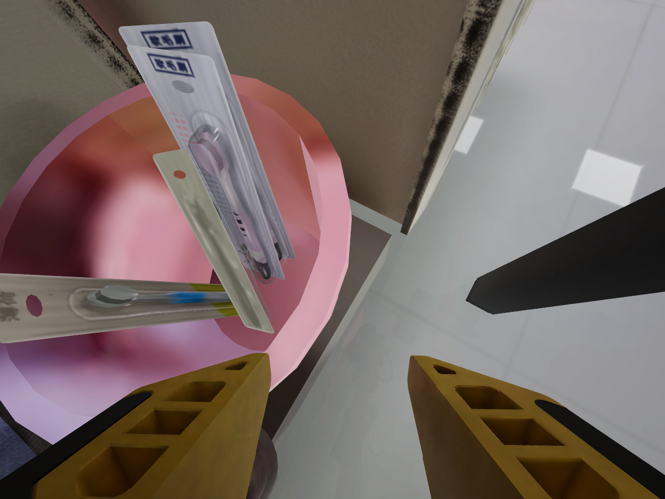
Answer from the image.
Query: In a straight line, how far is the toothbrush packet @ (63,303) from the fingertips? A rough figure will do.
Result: 19 cm
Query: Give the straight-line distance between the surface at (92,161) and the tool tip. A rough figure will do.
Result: 22 cm
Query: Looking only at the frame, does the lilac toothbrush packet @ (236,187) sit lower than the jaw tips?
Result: No
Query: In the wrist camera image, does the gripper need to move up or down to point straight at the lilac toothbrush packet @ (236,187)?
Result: Up
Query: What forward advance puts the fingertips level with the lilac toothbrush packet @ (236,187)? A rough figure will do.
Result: 13 cm
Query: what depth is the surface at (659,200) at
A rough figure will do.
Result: 16 cm
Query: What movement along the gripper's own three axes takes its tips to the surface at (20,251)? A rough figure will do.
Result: Left 20 cm; up 1 cm; forward 8 cm
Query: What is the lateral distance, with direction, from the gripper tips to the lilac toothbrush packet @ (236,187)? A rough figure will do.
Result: Left 8 cm
